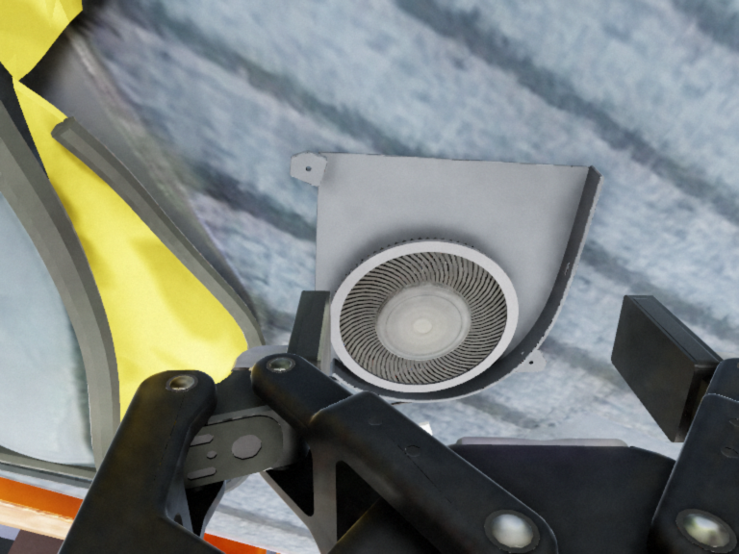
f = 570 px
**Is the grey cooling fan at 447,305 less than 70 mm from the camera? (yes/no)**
No.

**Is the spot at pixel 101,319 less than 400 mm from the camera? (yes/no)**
Yes.

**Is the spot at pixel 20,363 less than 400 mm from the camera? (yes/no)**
Yes.

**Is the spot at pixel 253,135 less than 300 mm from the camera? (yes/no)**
Yes.

